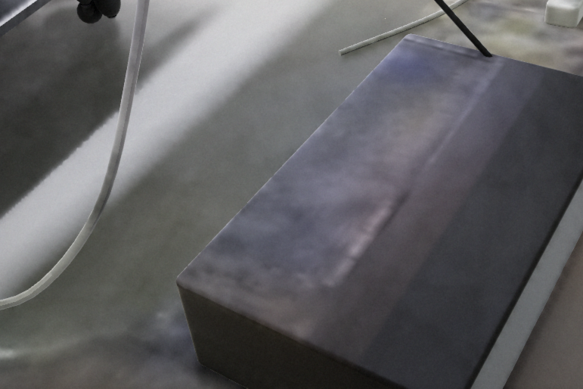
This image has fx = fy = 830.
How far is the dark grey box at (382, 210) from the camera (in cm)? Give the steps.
Real size ~ 20.7 cm
Opposite edges: (286, 162), (549, 295)
Size in pixels = sqrt((549 - 286)**2 + (295 - 162)**2) = 295 px
Distance = focal length * real size / size in pixels = 830 * 20.7 / 295 = 58.2 cm
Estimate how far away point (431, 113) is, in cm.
64.1
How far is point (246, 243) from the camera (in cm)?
55.0
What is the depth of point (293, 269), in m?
0.531
